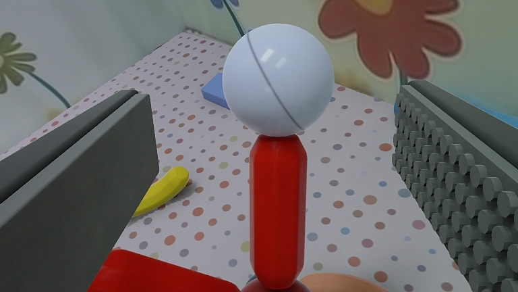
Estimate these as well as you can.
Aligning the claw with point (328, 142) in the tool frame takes 45 millimeters to the right and 89 millimeters down.
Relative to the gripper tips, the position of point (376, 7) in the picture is higher.
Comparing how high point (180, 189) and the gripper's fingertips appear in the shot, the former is lower.
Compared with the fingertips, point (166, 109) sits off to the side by 117 millimeters to the left.
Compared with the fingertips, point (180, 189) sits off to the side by 75 millimeters to the left.
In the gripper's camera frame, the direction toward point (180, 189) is down.
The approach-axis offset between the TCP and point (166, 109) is 350 millimeters.
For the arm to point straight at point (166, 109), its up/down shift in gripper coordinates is 97 millimeters down.
